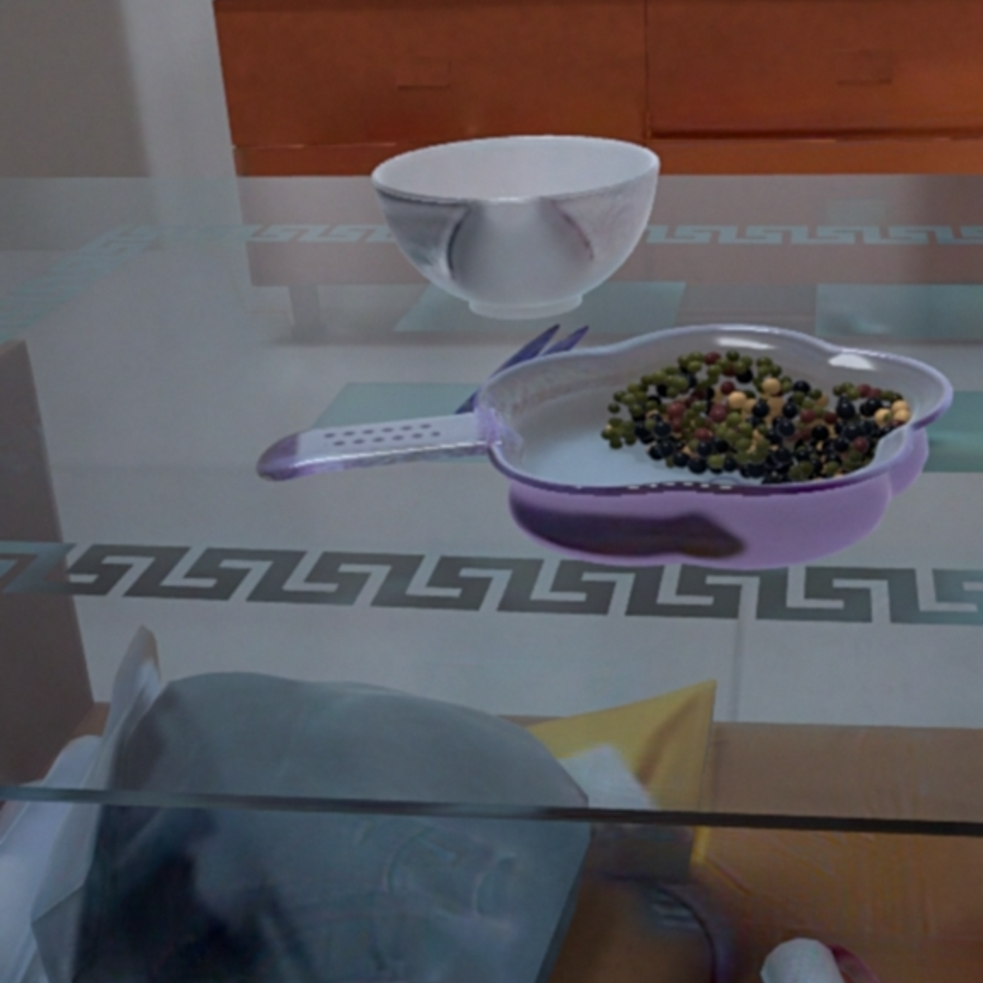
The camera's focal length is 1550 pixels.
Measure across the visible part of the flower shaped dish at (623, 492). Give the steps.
Actual size ≈ 18.8 cm
Edge pixels: (297, 433), (928, 452)
Size in pixels = √((928 - 297)² + (452 - 433)²) = 631 px
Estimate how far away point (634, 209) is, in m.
0.632
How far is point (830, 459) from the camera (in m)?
0.479
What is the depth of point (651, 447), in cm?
50.3
